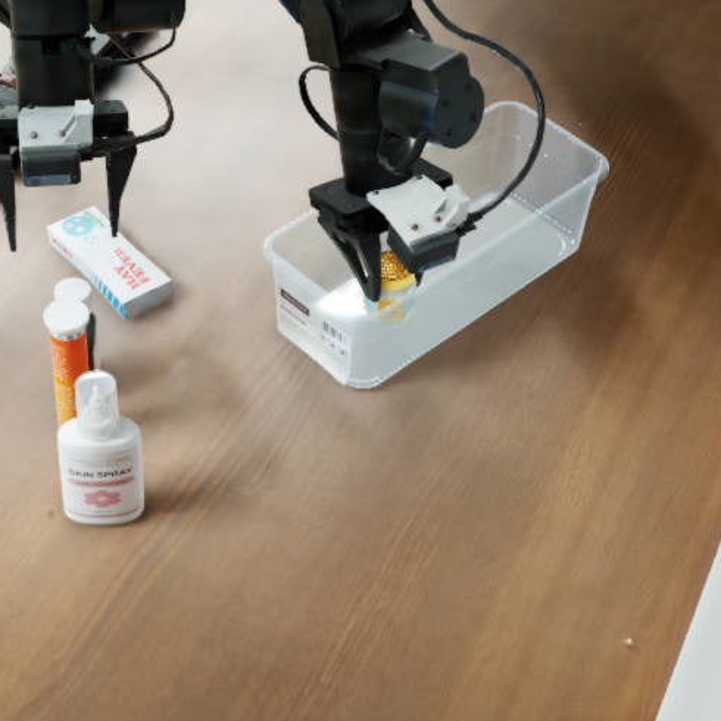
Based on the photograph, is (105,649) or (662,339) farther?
(662,339)

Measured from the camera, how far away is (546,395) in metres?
1.485

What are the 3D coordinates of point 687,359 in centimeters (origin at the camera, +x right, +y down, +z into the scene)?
(28.6, -0.1, 152.5)

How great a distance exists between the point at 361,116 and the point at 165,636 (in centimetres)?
42.1

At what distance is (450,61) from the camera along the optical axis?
1.280 m

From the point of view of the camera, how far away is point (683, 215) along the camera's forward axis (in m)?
1.660

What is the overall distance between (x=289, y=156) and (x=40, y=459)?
440mm

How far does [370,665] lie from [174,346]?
1.185 feet

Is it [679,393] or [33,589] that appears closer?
[33,589]

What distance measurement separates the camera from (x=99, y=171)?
1653mm

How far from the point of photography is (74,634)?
1.285 meters

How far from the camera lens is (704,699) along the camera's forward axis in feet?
2.776

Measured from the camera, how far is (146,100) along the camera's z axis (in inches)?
68.24

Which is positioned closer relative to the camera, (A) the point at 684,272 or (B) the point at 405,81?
(B) the point at 405,81

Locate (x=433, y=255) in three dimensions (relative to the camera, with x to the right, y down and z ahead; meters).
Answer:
(0.056, -0.080, 1.333)

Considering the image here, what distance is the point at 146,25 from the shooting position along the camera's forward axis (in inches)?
51.30

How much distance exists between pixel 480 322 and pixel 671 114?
379 millimetres
